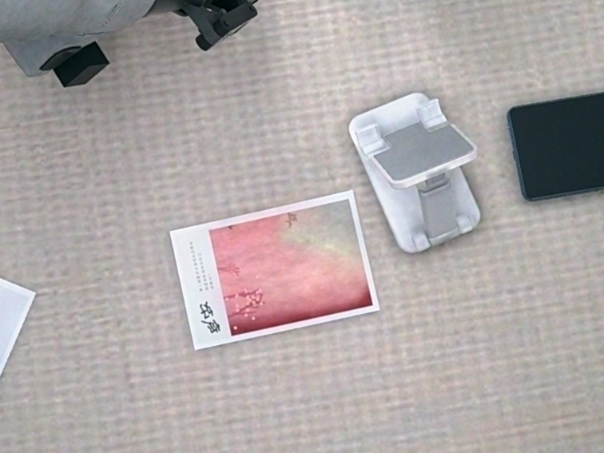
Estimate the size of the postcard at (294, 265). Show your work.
True size ≈ 13.8 cm
Edges: (182, 291), (365, 250)
Size in pixels = sqrt((365 - 182)^2 + (291 - 250)^2) = 188 px
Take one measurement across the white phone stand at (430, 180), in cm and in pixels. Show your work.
True size ≈ 11.3 cm
Edges: (396, 99), (455, 237)
Size in pixels = sqrt((455 - 396)^2 + (237 - 99)^2) = 150 px
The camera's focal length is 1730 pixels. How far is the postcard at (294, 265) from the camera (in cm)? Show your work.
Distance = focal length * true size / size in pixels = 1730 * 13.8 / 188 = 127.0 cm
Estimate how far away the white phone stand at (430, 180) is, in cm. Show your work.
Distance = focal length * true size / size in pixels = 1730 * 11.3 / 150 = 130.3 cm
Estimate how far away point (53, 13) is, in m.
1.008
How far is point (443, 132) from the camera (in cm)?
123.9
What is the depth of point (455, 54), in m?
1.319
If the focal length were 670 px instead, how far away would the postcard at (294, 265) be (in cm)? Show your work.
Distance = focal length * true size / size in pixels = 670 * 13.8 / 188 = 49.2 cm
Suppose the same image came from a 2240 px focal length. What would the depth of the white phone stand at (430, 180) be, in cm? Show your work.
Distance = focal length * true size / size in pixels = 2240 * 11.3 / 150 = 168.7 cm
